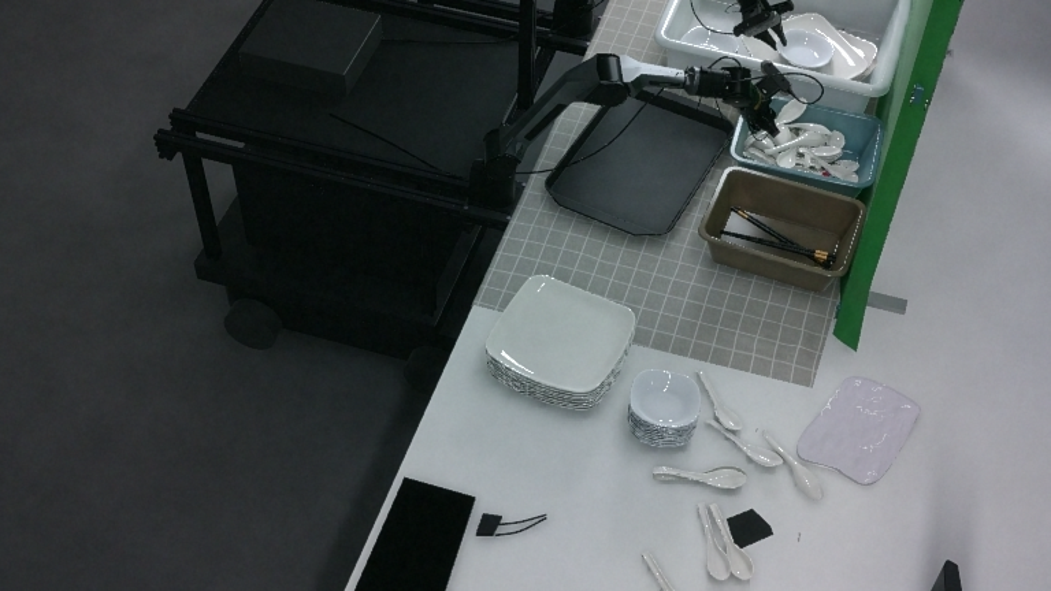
Wider than 0.07 metres? I mean the pale lavender slab at pixel (849, 438). (yes/no) yes
How far off is the black slab at pixel (403, 542) from whoever took this picture? Tell me briefly. Depth: 2.29 metres.
How wide is the brown bin at pixel (828, 209)? Tell me briefly. Best guess: 0.30 metres.
What's the dish at pixel (672, 408)'s width? Tell me briefly. Looks like 0.13 metres.
Can you tell how far the white dish at pixel (819, 51) is from the camera? Tell me briefly. It's roughly 3.10 metres from the lens.
Am I right that the plate at pixel (567, 352) is wider than 0.4 metres? (yes/no) no
